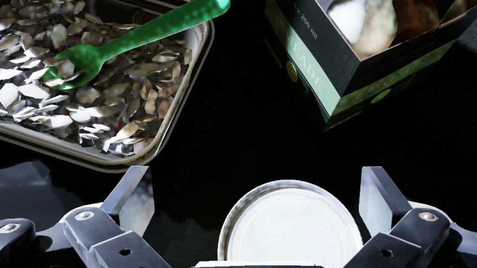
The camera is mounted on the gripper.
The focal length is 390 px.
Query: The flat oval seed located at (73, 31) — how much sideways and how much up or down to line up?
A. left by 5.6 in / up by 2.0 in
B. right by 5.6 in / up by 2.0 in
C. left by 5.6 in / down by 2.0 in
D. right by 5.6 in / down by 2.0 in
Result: A
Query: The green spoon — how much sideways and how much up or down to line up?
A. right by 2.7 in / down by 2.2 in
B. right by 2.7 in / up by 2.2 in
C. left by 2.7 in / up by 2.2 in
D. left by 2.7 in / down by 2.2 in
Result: C
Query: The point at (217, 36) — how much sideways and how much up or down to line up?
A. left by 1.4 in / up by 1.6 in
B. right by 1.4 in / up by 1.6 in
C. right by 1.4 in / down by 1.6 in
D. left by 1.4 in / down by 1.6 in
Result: A
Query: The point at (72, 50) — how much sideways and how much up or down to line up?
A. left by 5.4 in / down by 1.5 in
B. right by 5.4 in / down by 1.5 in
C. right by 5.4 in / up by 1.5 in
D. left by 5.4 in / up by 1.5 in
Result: D
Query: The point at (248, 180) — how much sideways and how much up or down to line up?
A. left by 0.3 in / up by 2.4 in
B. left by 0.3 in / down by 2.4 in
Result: B
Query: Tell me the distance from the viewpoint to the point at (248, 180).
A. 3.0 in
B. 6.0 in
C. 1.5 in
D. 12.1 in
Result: D
